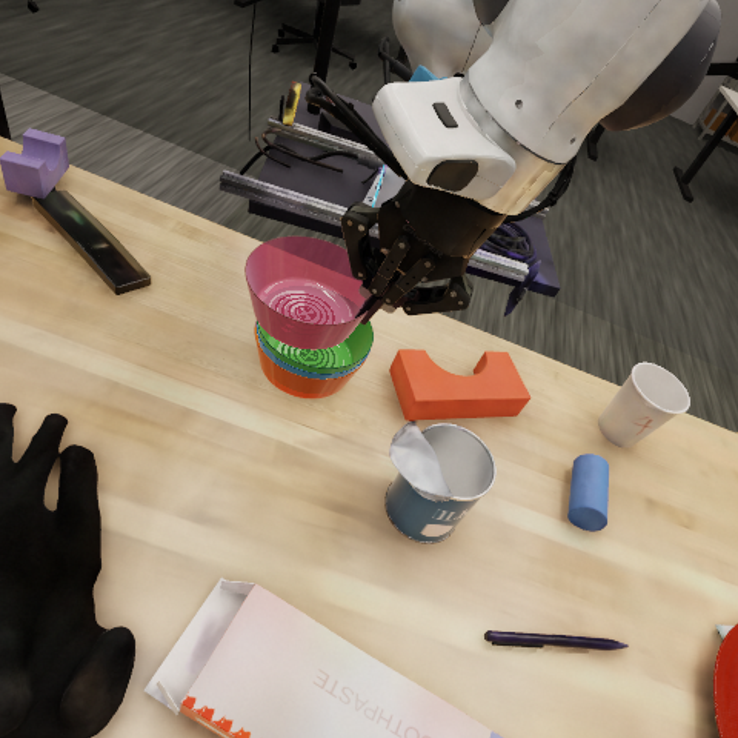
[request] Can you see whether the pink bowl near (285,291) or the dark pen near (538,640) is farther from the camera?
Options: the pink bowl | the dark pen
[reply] the pink bowl
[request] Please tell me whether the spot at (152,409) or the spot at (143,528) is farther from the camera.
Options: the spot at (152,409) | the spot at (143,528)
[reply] the spot at (152,409)
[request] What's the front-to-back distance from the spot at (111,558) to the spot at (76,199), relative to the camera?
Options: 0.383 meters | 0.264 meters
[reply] 0.264 meters
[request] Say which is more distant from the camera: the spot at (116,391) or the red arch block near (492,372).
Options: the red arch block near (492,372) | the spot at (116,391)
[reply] the red arch block near (492,372)
